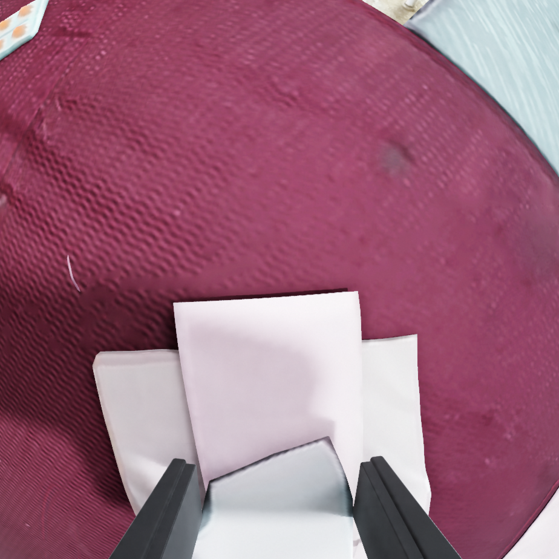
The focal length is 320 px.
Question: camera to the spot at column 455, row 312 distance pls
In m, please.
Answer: 0.105 meters

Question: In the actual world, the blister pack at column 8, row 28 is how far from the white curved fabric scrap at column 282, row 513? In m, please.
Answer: 0.264 meters

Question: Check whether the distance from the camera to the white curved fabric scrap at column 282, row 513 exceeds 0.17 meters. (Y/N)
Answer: N

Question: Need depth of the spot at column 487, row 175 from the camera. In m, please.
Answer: 0.104 meters

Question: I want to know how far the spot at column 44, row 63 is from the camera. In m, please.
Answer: 0.096 meters

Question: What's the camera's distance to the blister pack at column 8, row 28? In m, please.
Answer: 0.090 meters

